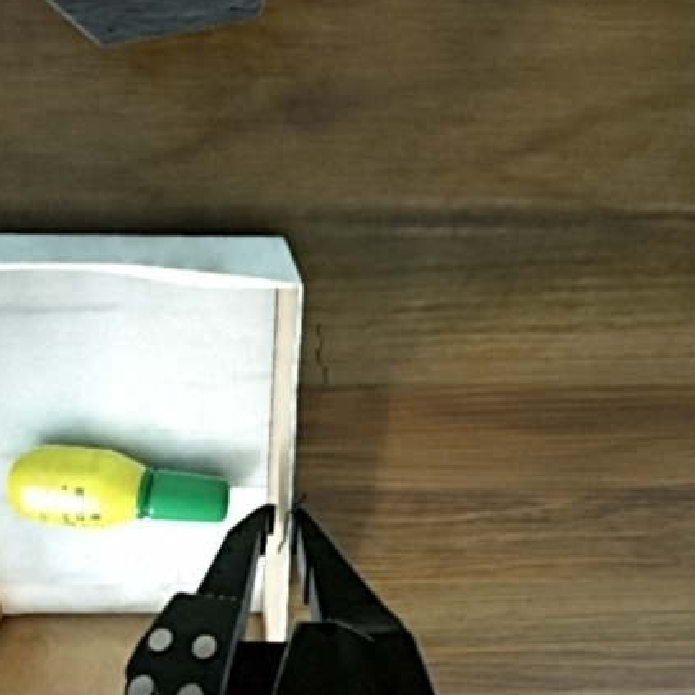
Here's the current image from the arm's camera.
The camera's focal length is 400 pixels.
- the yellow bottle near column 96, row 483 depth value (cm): 14.4
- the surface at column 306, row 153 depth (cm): 15.1
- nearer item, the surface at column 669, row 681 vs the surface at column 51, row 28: surface at column 51, row 28
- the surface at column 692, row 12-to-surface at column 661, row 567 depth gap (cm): 13.3
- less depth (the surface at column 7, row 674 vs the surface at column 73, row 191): surface at column 73, row 191
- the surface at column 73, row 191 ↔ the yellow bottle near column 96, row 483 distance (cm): 11.8
